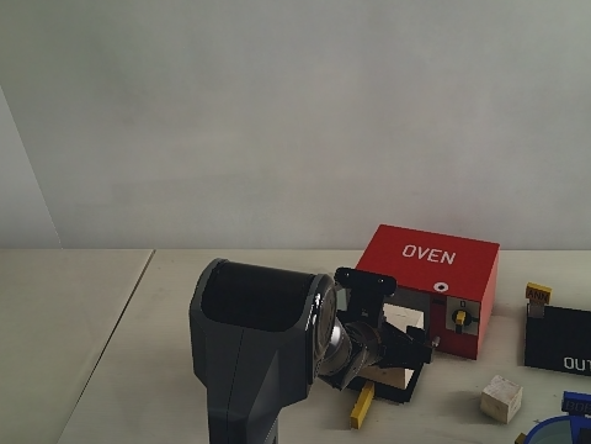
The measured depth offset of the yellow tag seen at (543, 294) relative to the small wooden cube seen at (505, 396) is 13.3 cm.
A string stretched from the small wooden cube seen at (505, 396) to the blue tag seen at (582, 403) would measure 11.7 cm.
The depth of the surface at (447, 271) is 95.6 cm.
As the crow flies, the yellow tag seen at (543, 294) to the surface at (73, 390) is 75.1 cm.
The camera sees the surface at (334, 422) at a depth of 89.5 cm.
